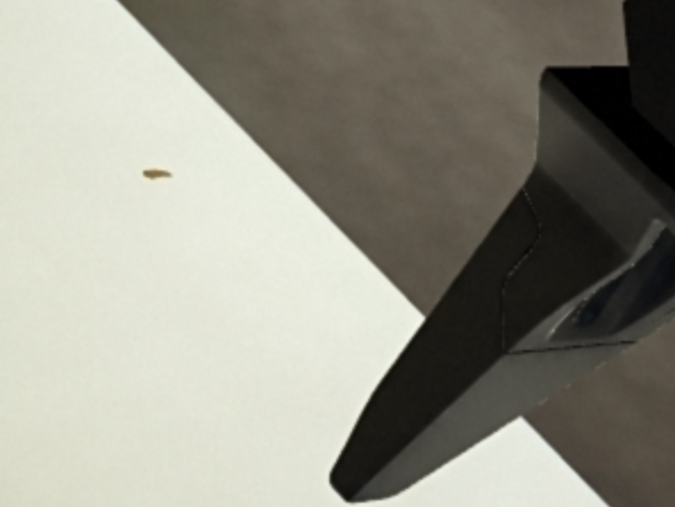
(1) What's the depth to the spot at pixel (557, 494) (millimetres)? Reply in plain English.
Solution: I'd estimate 747 mm.
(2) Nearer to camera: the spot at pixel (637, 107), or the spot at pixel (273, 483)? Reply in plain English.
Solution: Pretty sure it's the spot at pixel (637, 107).
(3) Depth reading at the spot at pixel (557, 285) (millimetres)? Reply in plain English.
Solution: Roughly 524 mm.
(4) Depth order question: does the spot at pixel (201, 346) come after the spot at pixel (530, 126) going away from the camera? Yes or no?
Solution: No
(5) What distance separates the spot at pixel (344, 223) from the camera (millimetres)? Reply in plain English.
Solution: Close to 2036 mm.
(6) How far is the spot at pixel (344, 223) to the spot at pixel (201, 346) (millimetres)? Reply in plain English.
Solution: My estimate is 1284 mm.
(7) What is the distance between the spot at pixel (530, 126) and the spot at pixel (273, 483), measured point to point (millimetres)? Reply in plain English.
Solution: They're about 1379 mm apart.
